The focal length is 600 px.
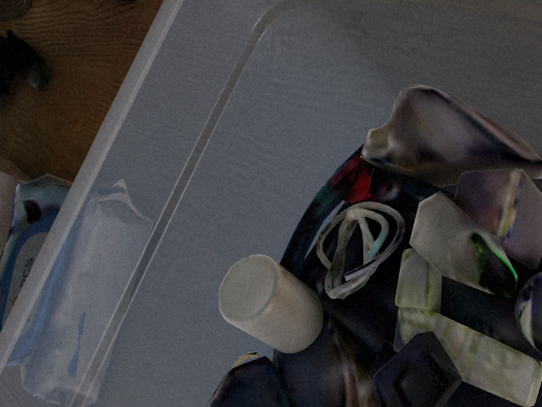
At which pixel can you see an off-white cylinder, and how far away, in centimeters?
(262, 287), 31.6 centimeters

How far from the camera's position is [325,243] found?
36.9cm

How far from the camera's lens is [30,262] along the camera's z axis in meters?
0.47

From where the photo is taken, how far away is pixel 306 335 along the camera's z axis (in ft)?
1.10

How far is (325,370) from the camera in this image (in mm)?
337

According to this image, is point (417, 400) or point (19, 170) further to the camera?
point (19, 170)

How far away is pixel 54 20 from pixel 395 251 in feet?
1.78

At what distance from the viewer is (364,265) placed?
0.32 m

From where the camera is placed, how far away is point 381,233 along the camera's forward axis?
331 mm

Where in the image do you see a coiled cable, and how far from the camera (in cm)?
(349, 223), 35.8 cm

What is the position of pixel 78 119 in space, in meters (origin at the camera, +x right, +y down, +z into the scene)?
(-0.197, -0.086, 0.609)

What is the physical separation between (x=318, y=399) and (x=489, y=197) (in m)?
0.15

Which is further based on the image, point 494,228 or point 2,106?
point 2,106

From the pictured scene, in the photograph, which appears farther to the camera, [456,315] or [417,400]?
[456,315]

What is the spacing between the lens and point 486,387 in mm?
276

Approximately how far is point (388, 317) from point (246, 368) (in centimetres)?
9.3

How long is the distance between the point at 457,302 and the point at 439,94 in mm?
109

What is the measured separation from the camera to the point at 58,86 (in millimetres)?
650

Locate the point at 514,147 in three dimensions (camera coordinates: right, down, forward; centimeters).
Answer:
(12.4, -2.9, 30.4)
